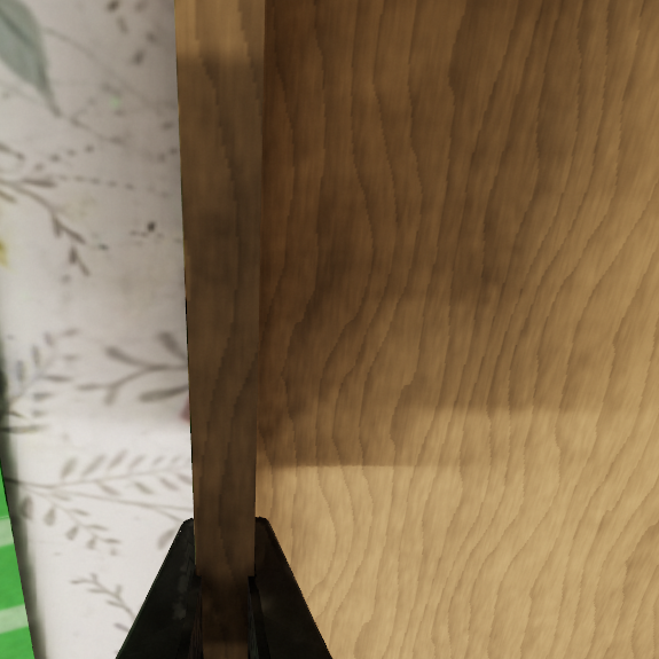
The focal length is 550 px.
Operator: Depth comparison between point (313, 457) and point (475, 581): which is farther?
Robot: point (475, 581)
Operator: Compute the depth of point (222, 605) in camera coordinates.
Robot: approximately 7.7 cm
Operator: How much distance separates the camera from point (96, 99)?
Robot: approximately 8.4 cm
Operator: I want to know how far point (245, 450) is from the camera.
Robot: approximately 6.7 cm
Operator: How far does point (296, 57) lie from the point of view of this shot?
Robot: approximately 8.2 cm
Operator: Checking: how far is point (12, 103) from my camera right now?
Robot: approximately 8.2 cm
